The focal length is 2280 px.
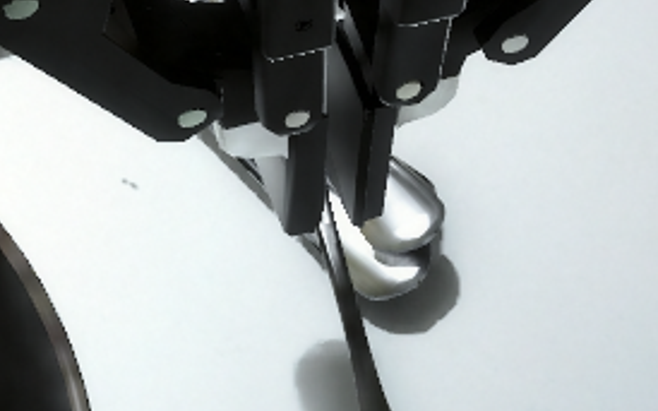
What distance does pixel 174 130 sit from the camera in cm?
37.8

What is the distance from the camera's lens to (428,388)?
0.483 metres

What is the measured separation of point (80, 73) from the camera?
357mm

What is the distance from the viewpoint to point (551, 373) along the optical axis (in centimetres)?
48.7

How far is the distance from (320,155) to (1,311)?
0.207 ft

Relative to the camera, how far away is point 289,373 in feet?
1.586

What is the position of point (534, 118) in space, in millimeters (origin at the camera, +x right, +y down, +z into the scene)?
(47, -20, 523)

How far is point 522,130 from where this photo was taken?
0.521 meters

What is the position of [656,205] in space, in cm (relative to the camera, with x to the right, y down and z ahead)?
(7.3, 0.0, 51.2)

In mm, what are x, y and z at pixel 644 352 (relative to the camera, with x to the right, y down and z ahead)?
(67, 31, 491)

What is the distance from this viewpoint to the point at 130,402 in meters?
0.478

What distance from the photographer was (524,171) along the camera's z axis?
0.515 m

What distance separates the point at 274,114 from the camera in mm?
382
